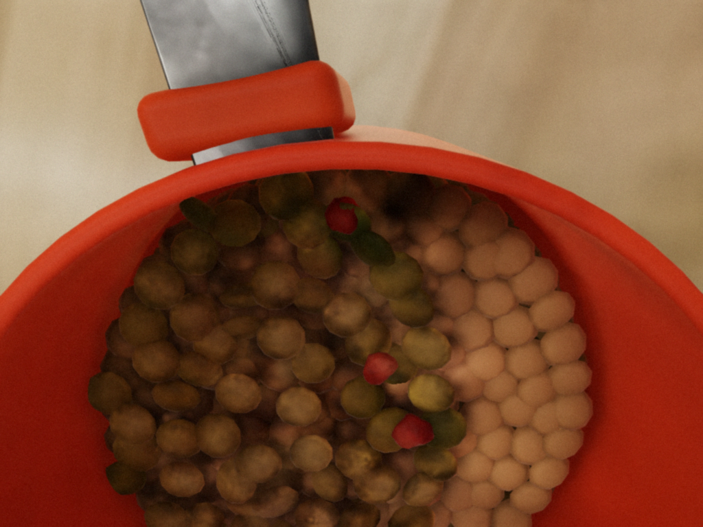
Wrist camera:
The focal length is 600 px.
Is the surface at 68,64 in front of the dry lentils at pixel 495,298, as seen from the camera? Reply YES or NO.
NO
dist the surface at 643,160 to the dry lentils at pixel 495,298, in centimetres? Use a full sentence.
The 3D distance between the surface at 643,160 and the dry lentils at pixel 495,298 comes to 7.6 cm.
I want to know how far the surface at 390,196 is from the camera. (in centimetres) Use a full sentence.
The estimated depth of the surface at 390,196 from the camera is 7.0 cm.
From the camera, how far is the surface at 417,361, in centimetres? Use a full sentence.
From the viewpoint of this photo, the surface at 417,361 is 7.4 cm away.
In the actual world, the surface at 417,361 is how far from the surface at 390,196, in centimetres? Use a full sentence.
The distance from the surface at 417,361 to the surface at 390,196 is 2.0 cm.
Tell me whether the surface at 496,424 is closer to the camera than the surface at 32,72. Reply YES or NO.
YES
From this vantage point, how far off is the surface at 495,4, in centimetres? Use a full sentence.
The distance between the lens and the surface at 495,4 is 11.8 cm.
